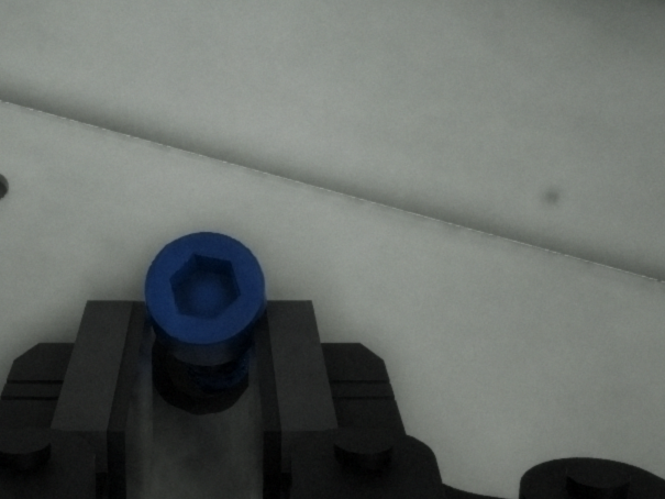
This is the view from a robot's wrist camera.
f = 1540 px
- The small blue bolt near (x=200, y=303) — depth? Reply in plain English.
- It's about 16.4 cm away.
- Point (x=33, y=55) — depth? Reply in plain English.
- It's about 19.2 cm away.
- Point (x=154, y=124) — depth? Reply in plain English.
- It's about 19.4 cm away.
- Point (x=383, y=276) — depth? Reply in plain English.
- It's about 18.8 cm away.
